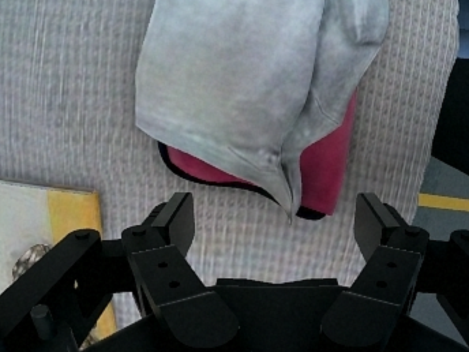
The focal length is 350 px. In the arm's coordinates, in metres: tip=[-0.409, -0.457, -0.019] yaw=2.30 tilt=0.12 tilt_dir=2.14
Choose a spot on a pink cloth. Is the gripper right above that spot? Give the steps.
Pink cloth: pixel (329, 149)
Where the gripper would land: (261, 170)
Error right in the image ~ 0.050 m
Error up in the image ~ 0.004 m
Image right, in the arm's axes = (cos(yaw), sin(yaw)) = (cos(2.30), sin(2.30)) = (-0.666, 0.746)
Image up, in the arm's axes = (-sin(yaw), cos(yaw)) = (-0.746, -0.666)
Move = error right * image right + error up * image up = 0.050 * (-0.666, 0.746) + 0.004 * (-0.746, -0.666) = (-0.036, 0.035) m
Goal = tip + move = (-0.409, -0.457) + (-0.036, 0.035) = (-0.445, -0.422) m
Length of the move = sqrt((-0.036)**2 + 0.035**2) = 0.050 m
Lined up (within 0.02 m)? 0.050 >= 0.02, so no
